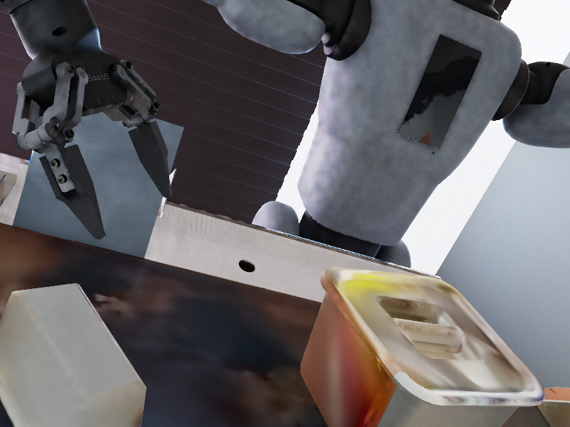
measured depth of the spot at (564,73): 86.1 centimetres
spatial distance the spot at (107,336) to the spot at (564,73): 76.9 centimetres
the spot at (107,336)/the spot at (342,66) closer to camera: the spot at (107,336)
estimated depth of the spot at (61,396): 36.7 centimetres
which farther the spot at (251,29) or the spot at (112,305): the spot at (251,29)
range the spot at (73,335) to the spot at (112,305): 14.6 centimetres
